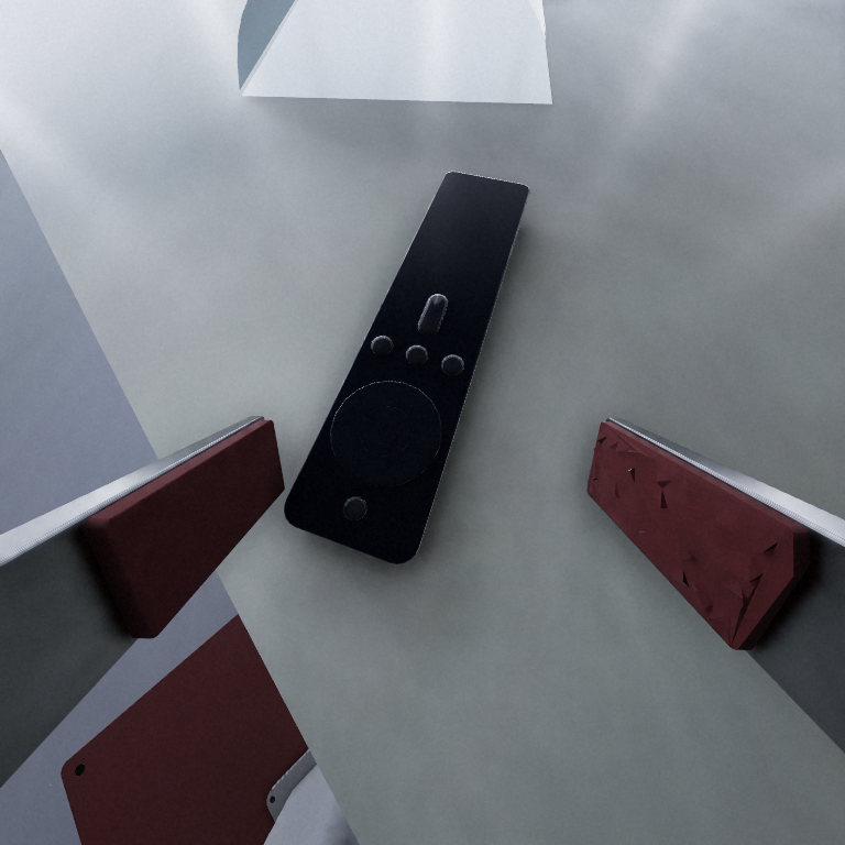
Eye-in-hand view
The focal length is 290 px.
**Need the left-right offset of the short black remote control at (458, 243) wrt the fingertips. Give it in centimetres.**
0.9 cm right

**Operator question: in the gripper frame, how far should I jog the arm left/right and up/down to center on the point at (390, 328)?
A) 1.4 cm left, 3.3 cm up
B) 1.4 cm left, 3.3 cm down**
A

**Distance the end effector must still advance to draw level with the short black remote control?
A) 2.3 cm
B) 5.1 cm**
B

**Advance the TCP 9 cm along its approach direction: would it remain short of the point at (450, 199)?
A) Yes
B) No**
B

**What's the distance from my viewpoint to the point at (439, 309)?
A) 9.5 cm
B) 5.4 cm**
A

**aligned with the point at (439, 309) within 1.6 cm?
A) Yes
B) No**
B

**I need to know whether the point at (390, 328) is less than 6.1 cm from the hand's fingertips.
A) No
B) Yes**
B

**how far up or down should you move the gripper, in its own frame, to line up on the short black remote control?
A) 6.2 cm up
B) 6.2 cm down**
A

